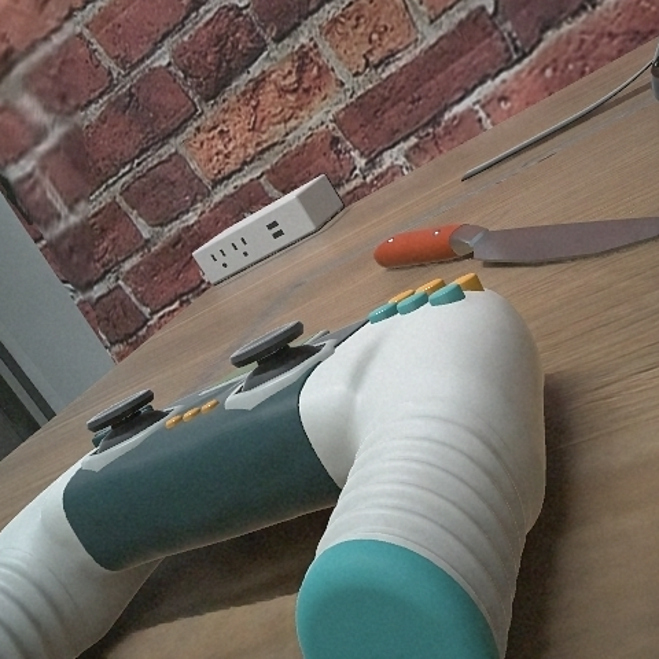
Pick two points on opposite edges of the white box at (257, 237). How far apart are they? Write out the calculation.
Actual size ≈ 15.8 cm
Edges: (202, 270), (337, 192)
Size in the image = √((337 - 202)² + (270 - 192)²) = 156 px
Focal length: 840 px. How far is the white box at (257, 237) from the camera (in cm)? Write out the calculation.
Distance from the camera = focal length × actual size / size in the image = 840 × 15.8 / 156 = 85.1 cm
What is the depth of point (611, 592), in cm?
12.9
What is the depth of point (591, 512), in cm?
15.0
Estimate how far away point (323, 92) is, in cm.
85.0
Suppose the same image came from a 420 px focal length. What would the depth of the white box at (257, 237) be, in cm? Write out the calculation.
Distance from the camera = focal length × actual size / size in the image = 420 × 15.8 / 156 = 42.5 cm
